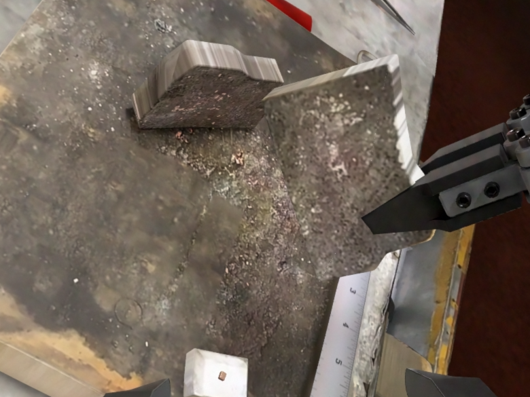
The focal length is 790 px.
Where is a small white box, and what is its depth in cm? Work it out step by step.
Location: (205, 389)
Endpoints: (184, 372), (247, 384)
Size in pixels = √((247 − 184)² + (384 − 372)²) = 64 px
True size ≈ 3.1 cm
Depth = focal length × true size ÷ size in pixels = 790 × 3.1 ÷ 64 = 38.3 cm
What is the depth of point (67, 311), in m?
0.347
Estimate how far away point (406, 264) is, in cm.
85.9
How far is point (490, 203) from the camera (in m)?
0.272
